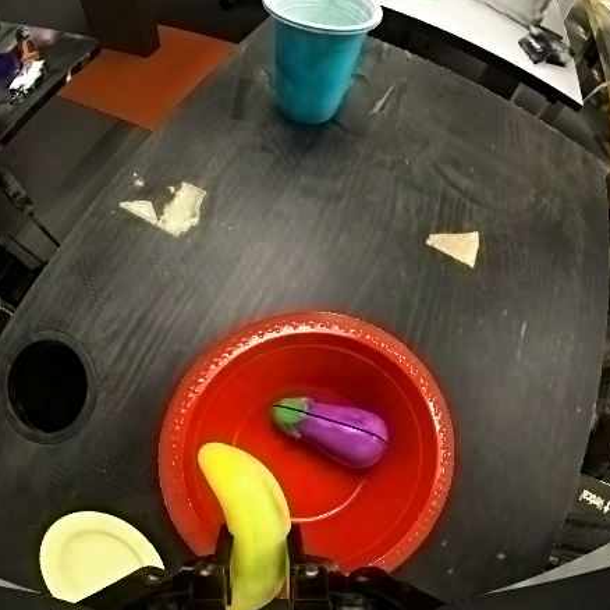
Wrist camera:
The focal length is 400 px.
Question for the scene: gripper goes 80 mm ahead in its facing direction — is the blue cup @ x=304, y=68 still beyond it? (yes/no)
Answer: Yes.
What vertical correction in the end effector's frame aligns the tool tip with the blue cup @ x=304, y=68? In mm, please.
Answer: Up by 309 mm.
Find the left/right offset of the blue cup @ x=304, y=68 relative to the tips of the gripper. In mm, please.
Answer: Right by 36 mm.
